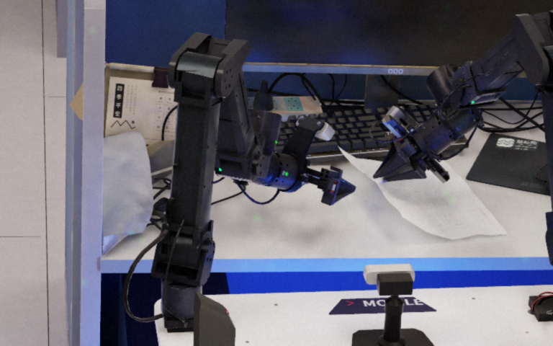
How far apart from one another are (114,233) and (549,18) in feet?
2.529

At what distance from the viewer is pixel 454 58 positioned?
3.595m

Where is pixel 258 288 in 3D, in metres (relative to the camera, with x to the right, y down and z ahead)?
(-0.035, 0.228, 3.955)

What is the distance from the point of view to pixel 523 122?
3.748 metres

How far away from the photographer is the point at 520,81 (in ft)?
12.508

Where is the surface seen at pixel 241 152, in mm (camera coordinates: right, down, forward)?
(-54, -32, 3086)

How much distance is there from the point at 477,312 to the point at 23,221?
1985 mm

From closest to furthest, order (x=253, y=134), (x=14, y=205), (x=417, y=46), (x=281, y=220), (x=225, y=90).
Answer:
(x=225, y=90), (x=253, y=134), (x=281, y=220), (x=417, y=46), (x=14, y=205)

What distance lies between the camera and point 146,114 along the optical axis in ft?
11.534

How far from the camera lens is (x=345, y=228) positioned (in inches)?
131.47

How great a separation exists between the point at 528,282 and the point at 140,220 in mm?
1050

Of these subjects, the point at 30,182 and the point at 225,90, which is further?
the point at 30,182

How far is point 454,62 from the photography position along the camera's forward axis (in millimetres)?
3598

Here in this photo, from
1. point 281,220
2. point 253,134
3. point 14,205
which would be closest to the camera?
point 253,134

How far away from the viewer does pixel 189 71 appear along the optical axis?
9.518 ft

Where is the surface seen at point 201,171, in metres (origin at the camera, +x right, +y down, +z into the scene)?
(-0.110, -0.002, 2.934)

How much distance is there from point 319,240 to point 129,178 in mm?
341

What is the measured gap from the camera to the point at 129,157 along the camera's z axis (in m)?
3.414

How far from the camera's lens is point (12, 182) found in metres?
5.028

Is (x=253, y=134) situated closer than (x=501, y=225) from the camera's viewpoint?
Yes

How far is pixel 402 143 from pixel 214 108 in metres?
0.510

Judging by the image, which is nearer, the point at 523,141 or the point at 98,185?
the point at 98,185

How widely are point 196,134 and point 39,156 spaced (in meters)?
2.299
